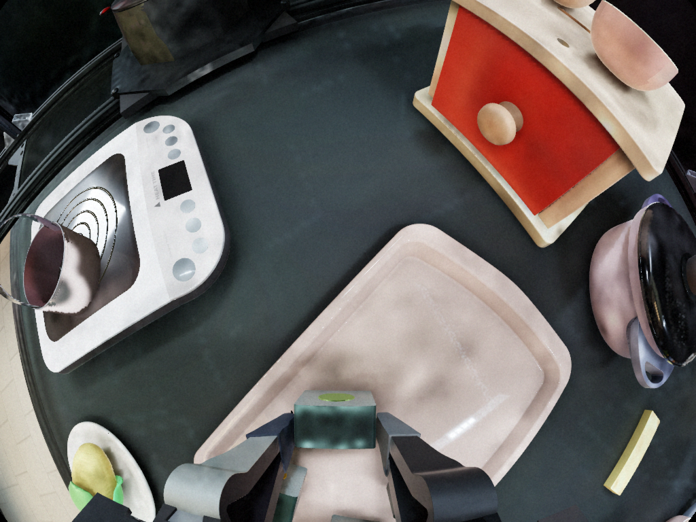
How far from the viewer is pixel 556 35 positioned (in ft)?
0.29

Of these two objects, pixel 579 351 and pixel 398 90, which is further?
pixel 398 90

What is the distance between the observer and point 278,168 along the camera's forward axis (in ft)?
0.64

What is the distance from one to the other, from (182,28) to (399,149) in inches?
8.70

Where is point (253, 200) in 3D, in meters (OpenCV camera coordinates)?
(-0.063, -0.040, 0.188)

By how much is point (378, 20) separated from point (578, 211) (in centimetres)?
27.0

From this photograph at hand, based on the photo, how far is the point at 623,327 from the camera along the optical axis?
0.13m

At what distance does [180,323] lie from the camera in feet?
0.55

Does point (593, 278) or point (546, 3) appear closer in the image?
point (546, 3)

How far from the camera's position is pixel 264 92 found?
0.21 m

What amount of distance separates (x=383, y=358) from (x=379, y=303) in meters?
0.03

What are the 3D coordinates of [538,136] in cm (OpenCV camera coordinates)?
(10.5, -6.8, 12.9)

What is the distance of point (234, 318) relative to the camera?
16.8 cm

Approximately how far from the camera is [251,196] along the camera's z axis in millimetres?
189

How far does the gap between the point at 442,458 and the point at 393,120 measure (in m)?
0.21

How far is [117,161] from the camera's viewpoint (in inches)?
6.43

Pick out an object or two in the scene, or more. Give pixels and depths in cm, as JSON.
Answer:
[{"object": "yellow block", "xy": [639, 427], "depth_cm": 13.3}, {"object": "white toy appliance", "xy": [171, 192], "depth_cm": 16.0}]

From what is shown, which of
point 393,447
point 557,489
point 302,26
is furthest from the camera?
point 302,26
